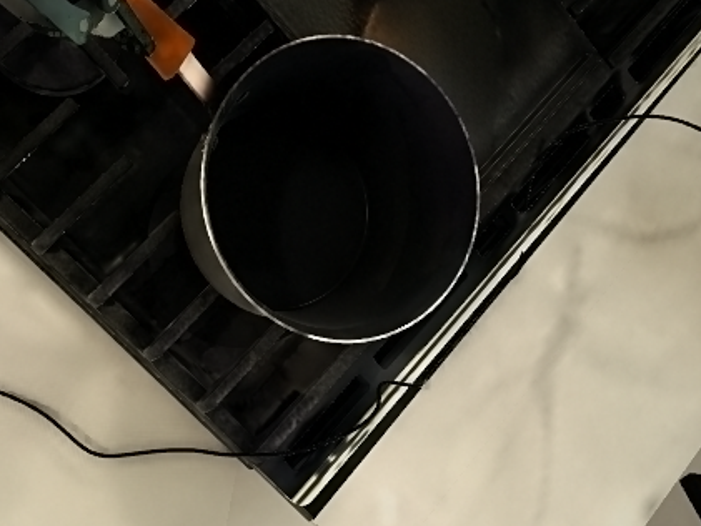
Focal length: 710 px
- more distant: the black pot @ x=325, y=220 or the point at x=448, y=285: black pot @ x=325, y=220
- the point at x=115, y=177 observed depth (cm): 51.3
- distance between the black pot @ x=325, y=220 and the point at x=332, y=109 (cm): 8.8
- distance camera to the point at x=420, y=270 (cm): 51.3
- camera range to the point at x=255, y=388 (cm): 61.7
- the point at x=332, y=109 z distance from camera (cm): 55.4
